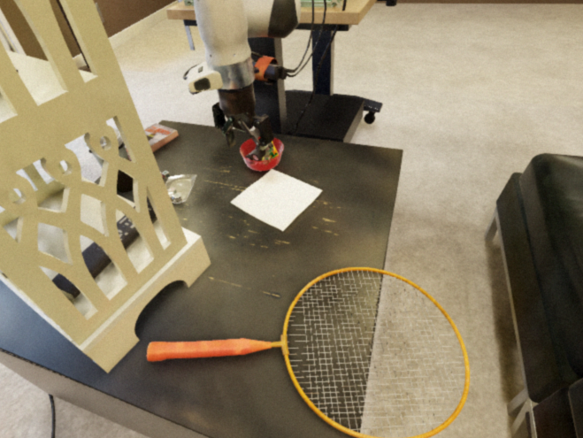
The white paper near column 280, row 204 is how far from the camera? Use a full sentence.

Relative to the camera, the white paper near column 280, row 204 sits at a depth of 836mm.

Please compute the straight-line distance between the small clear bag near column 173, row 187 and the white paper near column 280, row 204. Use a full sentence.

The white paper near column 280, row 204 lies at a distance from the small clear bag near column 173, row 187 of about 286mm.

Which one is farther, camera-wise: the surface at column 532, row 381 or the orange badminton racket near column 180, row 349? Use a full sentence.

Between the surface at column 532, row 381 and the orange badminton racket near column 180, row 349, the one lying at greater depth is the surface at column 532, row 381.

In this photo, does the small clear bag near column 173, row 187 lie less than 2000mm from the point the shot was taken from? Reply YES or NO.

YES

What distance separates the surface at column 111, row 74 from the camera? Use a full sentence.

The depth of the surface at column 111, row 74 is 402mm.

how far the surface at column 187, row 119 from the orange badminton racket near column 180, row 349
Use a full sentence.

The straight-line distance between the surface at column 187, row 119 and the orange badminton racket near column 180, row 349 is 1661mm.

